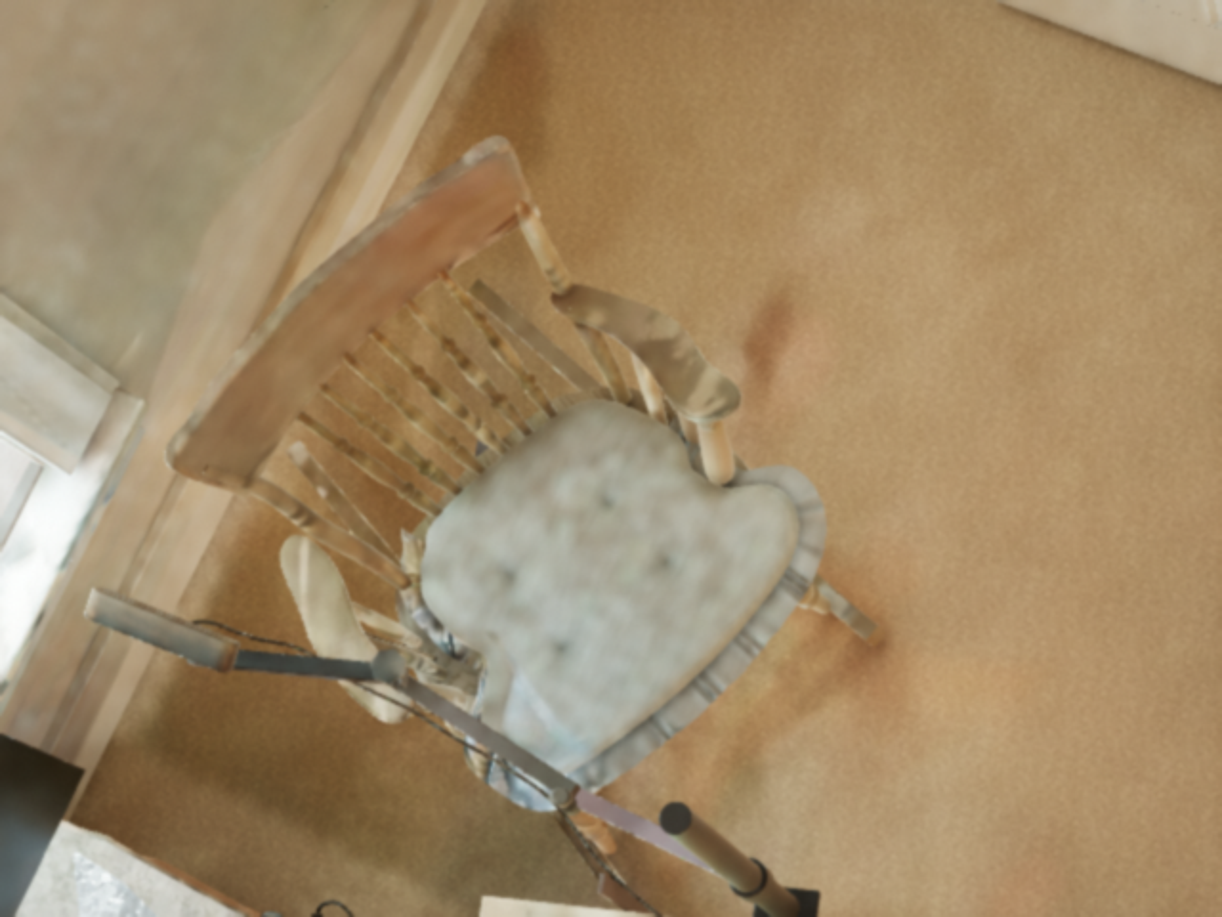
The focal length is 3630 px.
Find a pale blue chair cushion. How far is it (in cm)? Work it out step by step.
Position in the image: (611, 600)
Opposite edges: (479, 677), (758, 468)
Size in the image = sqrt((758 - 479)**2 + (677 - 468)**2) = 349 px
True size ~ 42.2 cm
Depth = focal length * true size / size in the image = 3630 * 42.2 / 349 = 438.9 cm
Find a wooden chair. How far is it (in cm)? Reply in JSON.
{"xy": [354, 314], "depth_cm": 414.7}
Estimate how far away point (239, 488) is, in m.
4.157
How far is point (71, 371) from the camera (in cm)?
439.2
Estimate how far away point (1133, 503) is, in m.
4.718
